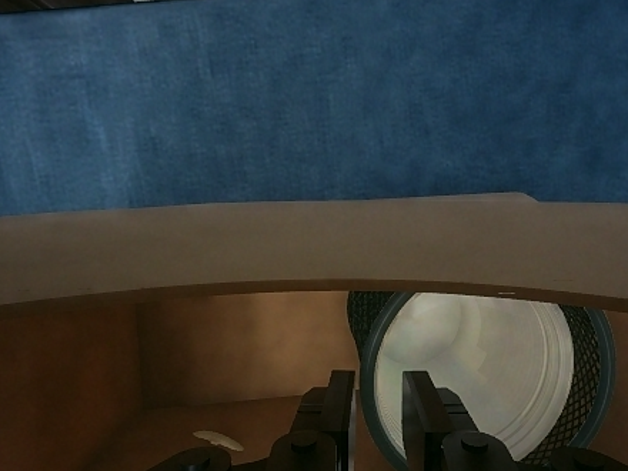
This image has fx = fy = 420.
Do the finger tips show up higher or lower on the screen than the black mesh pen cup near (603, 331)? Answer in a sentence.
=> In the image, the finger tips appear lower than the black mesh pen cup near (603, 331).
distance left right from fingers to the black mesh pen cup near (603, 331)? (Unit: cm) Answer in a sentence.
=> To line the gripper up with the black mesh pen cup near (603, 331), it needs to move 7.4 cm to the right.
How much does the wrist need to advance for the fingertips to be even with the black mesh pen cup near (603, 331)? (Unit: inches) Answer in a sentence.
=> In the pointing direction, the distance still to close between the jaws and the black mesh pen cup near (603, 331) is 0.9 in.
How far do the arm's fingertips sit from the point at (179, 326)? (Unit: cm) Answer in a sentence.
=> Measured from the fingertips, the point at (179, 326) is 15.1 cm away.
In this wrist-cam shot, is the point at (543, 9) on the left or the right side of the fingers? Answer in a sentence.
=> The lateral correction needed for the point at (543, 9) is to the right.
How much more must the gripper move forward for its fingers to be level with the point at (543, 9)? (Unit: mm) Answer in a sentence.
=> The gripper's remaining advance to be level with the point at (543, 9) is 127 mm.
